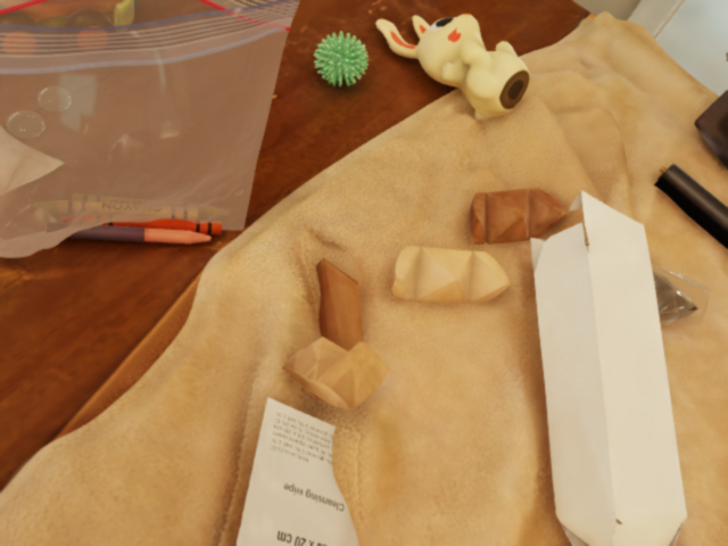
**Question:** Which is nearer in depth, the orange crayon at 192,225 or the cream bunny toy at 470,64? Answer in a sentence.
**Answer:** The orange crayon is closer to the camera.

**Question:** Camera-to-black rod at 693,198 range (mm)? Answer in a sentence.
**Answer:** The depth is 491 mm.

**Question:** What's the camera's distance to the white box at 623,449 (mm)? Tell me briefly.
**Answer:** Roughly 288 mm.

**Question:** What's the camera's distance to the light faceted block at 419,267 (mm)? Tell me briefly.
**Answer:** Looks like 371 mm.

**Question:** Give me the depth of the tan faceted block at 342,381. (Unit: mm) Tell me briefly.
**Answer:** 277 mm, roughly.

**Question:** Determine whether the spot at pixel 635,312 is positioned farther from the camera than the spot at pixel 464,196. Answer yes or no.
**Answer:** No.

